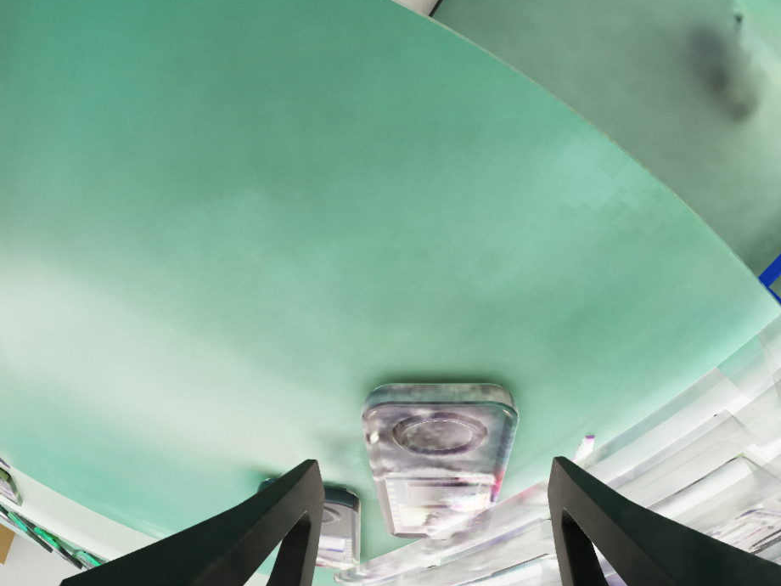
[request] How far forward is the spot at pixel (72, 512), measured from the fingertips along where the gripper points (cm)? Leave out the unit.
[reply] 9
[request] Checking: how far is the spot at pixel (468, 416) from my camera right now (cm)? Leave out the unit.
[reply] 12
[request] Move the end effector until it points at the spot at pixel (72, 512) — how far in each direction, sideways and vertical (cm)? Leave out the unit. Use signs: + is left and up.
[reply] (33, -19)
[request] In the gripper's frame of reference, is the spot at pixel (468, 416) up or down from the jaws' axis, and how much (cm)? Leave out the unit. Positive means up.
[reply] 1
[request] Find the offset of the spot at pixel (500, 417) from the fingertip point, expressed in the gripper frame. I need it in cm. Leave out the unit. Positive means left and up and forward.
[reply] (-2, 1, 2)
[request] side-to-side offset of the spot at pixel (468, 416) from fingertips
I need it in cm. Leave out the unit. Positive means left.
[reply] -1
